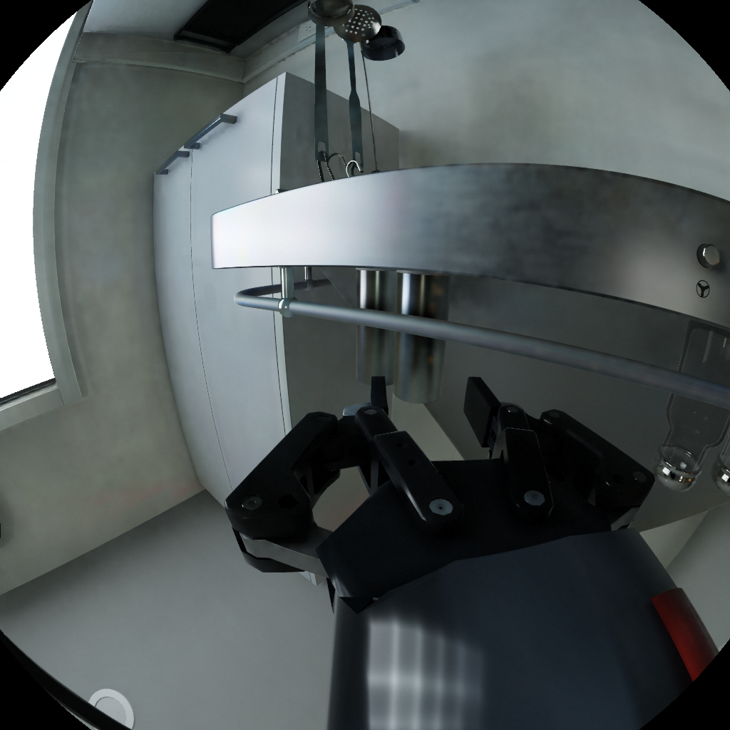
Which sits closer to the camera, pixel [519, 213] or the steel slotted skimmer at pixel [376, 25], in this frame?
Pixel [519, 213].

Verify: the steel ladle at pixel [332, 13] has smaller depth from the camera than the black tray at pixel [242, 31]. (yes/no)
Yes.

Pixel [146, 205] is how far from the camera?
Roughly 68.4 centimeters.

Give the depth of the cabinet door at pixel [182, 314] relative to the camera.
Roughly 68.3 centimeters.

From this vantage point, how far off is pixel [630, 430]?
Roughly 20.1 centimeters.

